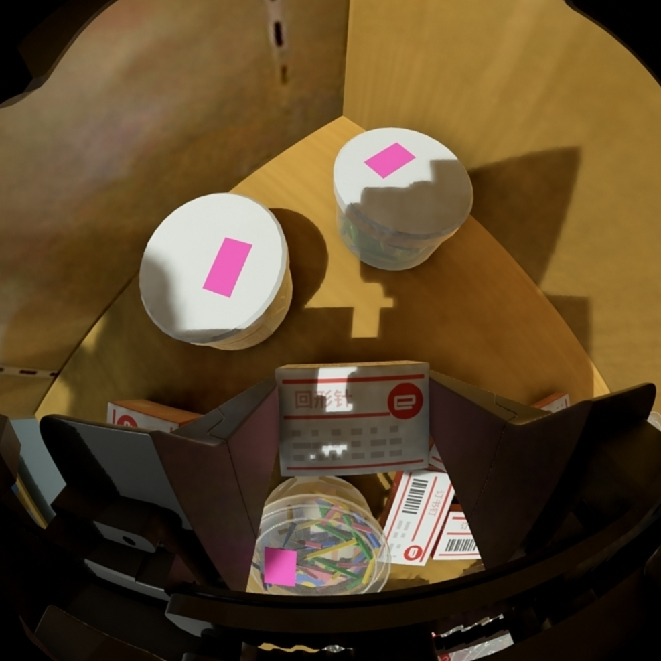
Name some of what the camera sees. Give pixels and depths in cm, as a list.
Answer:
- white lidded jar (217, 274): 9.6 cm

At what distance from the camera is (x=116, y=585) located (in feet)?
0.089

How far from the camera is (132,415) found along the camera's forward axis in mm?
101

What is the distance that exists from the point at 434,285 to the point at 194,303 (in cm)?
10.9

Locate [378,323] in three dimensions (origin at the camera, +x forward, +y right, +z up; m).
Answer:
(0.138, 0.022, 0.003)

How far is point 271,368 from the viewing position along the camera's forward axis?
0.439 feet

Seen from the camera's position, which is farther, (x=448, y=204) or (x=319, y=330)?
(x=319, y=330)

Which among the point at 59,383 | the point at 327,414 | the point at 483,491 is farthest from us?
the point at 59,383

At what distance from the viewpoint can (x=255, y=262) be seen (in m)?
0.097

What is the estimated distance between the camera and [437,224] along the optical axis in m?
0.102

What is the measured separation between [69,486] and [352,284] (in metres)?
0.131

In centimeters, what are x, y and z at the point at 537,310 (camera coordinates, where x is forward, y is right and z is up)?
(14.0, 11.6, 1.1)

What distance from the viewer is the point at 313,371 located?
3.79 inches

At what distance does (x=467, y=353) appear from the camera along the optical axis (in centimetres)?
13.6

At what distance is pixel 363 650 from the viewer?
0.024 m

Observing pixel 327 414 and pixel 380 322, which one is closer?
pixel 327 414

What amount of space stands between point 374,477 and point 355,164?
13.6 centimetres

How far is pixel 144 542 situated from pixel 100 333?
0.149 metres
